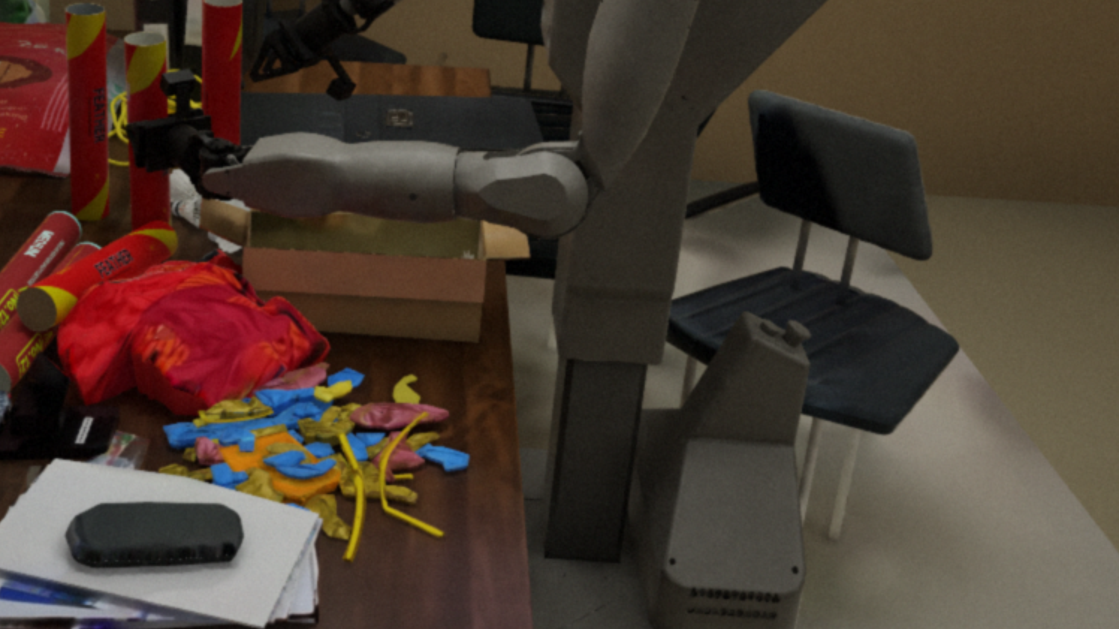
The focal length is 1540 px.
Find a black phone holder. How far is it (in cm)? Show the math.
Position in the image: (42, 406)
Edges: (13, 402), (110, 445)
Size in the image = √((110 − 13)² + (445 − 402)²) = 106 px
True size ≈ 12.9 cm
Depth = focal length × true size / size in the image = 1540 × 12.9 / 106 = 187.4 cm
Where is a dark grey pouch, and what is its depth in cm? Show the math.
Position in the image: (135, 544)
Edges: (64, 534), (243, 534)
Size in the image = 243 − 64 = 179 px
True size ≈ 18.3 cm
Depth = focal length × true size / size in the image = 1540 × 18.3 / 179 = 157.4 cm
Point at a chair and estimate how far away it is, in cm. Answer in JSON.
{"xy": [884, 201], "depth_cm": 265.7}
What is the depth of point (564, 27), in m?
2.086
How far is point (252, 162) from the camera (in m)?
1.988
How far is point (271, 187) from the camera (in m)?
1.994
